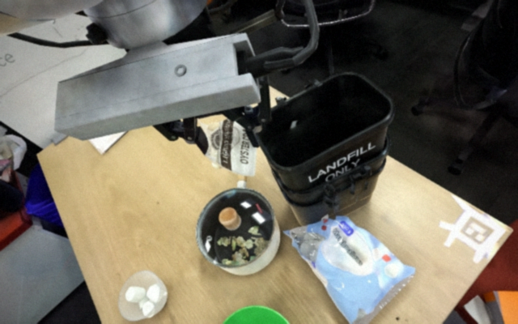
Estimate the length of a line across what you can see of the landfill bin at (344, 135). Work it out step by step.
Real size ≈ 19.3 cm
Edge pixels: (266, 158), (387, 94)
Size in pixels = √((387 − 266)² + (158 − 94)²) = 137 px
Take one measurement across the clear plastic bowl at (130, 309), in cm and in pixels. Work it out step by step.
Real size ≈ 9.3 cm
Edge pixels: (125, 281), (156, 313)
Size in pixels = √((156 − 125)² + (313 − 281)²) = 45 px
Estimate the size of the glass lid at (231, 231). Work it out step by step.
Real size ≈ 16.8 cm
Edge pixels: (205, 258), (266, 197)
Size in pixels = √((266 − 205)² + (258 − 197)²) = 86 px
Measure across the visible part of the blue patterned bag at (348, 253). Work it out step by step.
Real size ≈ 12.8 cm
Edge pixels: (321, 281), (369, 232)
Size in pixels = √((369 − 321)² + (281 − 232)²) = 69 px
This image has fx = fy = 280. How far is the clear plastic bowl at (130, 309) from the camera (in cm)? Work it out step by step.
Depth = focal length × real size ÷ size in pixels = 280 × 9.3 ÷ 45 = 57.9 cm
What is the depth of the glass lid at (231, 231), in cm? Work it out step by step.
Depth = focal length × real size ÷ size in pixels = 280 × 16.8 ÷ 86 = 54.7 cm
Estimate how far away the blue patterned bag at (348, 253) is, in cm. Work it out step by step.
Depth = focal length × real size ÷ size in pixels = 280 × 12.8 ÷ 69 = 51.9 cm
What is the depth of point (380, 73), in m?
1.83
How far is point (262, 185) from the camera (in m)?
0.70
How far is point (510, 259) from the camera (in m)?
0.65
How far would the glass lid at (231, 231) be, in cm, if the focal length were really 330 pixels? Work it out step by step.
Depth = focal length × real size ÷ size in pixels = 330 × 16.8 ÷ 86 = 64.5 cm
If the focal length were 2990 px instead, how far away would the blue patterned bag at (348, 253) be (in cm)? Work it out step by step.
Depth = focal length × real size ÷ size in pixels = 2990 × 12.8 ÷ 69 = 554.7 cm
